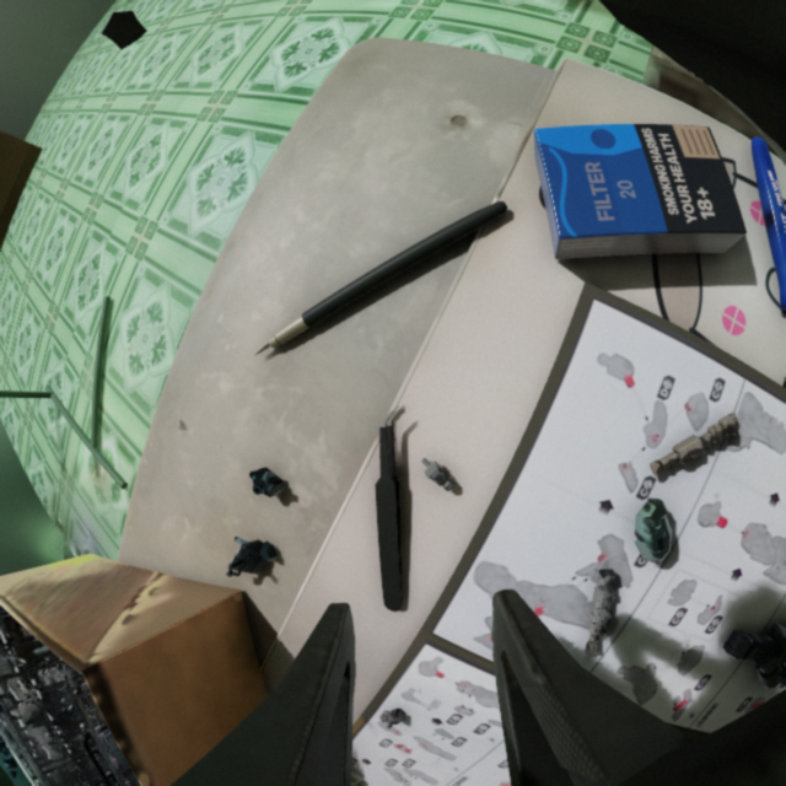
### Hey, is the dark angular block at 249,564 within 30 centimetres of your fingertips right now?
[A] Yes [B] No
[A] Yes

### How far must I translate sideways so my jaws align with the black hobby knife at 386,273?
Left by 0.9 centimetres

### Check which is nearer my gripper tips — the gray plastic runners at 46,677 or the black tweezers.
[A] the gray plastic runners [B] the black tweezers
[B] the black tweezers

### As the gripper's camera sees it, which way, up or down, to aim at the small blue box at 662,184?
[A] down [B] up
[B] up

### aim check on the spot at 307,569, tolerance 5 centimetres
[A] Yes [B] No
[B] No

### Robot self-check: advance 7.1 centimetres in gripper direction; still short of the black hobby knife at 386,273?
[A] Yes [B] No
[A] Yes

### What's the fingertip-to-target distance if the target is the spot at 463,194?
[A] 33.7 centimetres [B] 17.9 centimetres [C] 63.2 centimetres
[B] 17.9 centimetres

